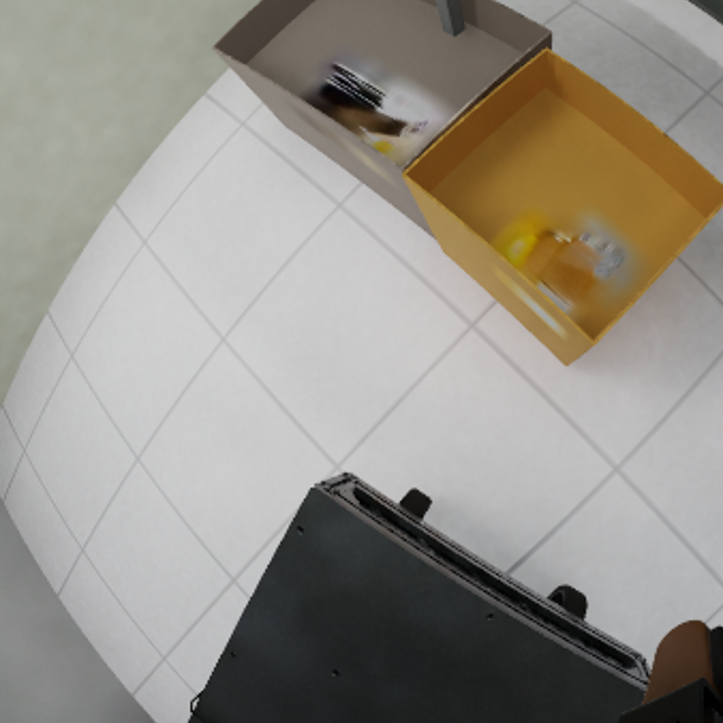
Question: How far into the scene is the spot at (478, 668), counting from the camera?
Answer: I'd estimate 50.6 cm.

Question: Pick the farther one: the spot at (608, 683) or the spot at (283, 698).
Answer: The spot at (283, 698) lies farther out.

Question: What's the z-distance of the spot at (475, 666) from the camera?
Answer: It's about 50.7 cm away.

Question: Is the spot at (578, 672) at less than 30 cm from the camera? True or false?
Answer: false

